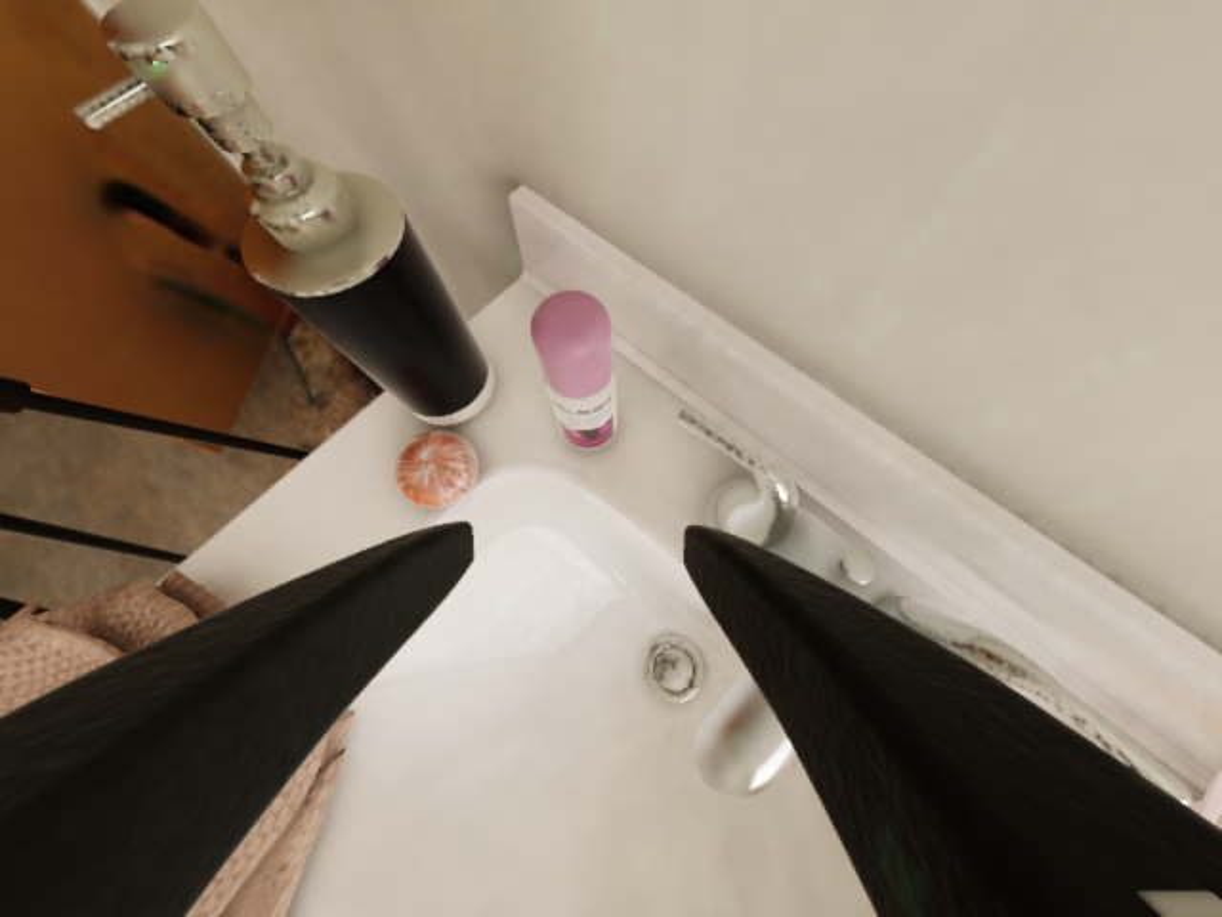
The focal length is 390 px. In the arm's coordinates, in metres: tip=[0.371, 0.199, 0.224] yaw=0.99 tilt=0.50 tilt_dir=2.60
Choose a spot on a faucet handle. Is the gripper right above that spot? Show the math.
Faucet handle: pixel (757, 512)
Going straight down, the gripper lands at: (608, 579)
Offset right in the image ≈ 0.079 m
Offset up in the image ≈ 0.027 m
Image right, in the arm's axes = (cos(yaw), sin(yaw)) = (cos(0.99), sin(0.99)) = (0.549, 0.836)
Image up, in the arm's axes = (-sin(yaw), cos(yaw)) = (-0.836, 0.549)
Move = offset right × image right + offset up × image up = 0.079 × (0.549, 0.836) + 0.027 × (-0.836, 0.549) = (0.021, 0.081) m
Target = tip + move = (0.371, 0.199) + (0.021, 0.081) = (0.392, 0.280) m
Length of the move = √(0.021² + 0.081²) = 0.084 m
Lined up (within 0.02 m)? 0.084 ≥ 0.02, so no
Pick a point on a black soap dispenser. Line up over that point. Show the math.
Black soap dispenser: pixel (396, 302)
Going straight down, the gripper lands at: (608, 579)
Offset right in the image ≈ -0.088 m
Offset up in the image ≈ 0.111 m
Image right, in the arm's axes = (cos(yaw), sin(yaw)) = (cos(0.99), sin(0.99)) = (0.549, 0.836)
Image up, in the arm's axes = (-sin(yaw), cos(yaw)) = (-0.836, 0.549)
Move = offset right × image right + offset up × image up = -0.088 × (0.549, 0.836) + 0.111 × (-0.836, 0.549) = (-0.141, -0.013) m
Target = tip + move = (0.371, 0.199) + (-0.141, -0.013) = (0.230, 0.186) m
Length of the move = √((-0.141)² + (-0.013)²) = 0.142 m
Lined up before moving (within 0.02 m)? 0.142 ≥ 0.02, so no
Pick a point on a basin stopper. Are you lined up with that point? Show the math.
Basin stopper: pixel (676, 671)
Going straight down, the gripper lands at: (608, 579)
Offset right in the image ≈ 0.059 m
Offset up in the image ≈ -0.076 m
Image right, in the arm's axes = (cos(yaw), sin(yaw)) = (cos(0.99), sin(0.99)) = (0.549, 0.836)
Image up, in the arm's axes = (-sin(yaw), cos(yaw)) = (-0.836, 0.549)
Move = offset right × image right + offset up × image up = 0.059 × (0.549, 0.836) + (-0.076) × (-0.836, 0.549) = (0.096, 0.008) m
Target = tip + move = (0.371, 0.199) + (0.096, 0.008) = (0.467, 0.207) m
Length of the move = √(0.096² + 0.008²) = 0.096 m
Lined up (within 0.02 m)? 0.096 ≥ 0.02, so no
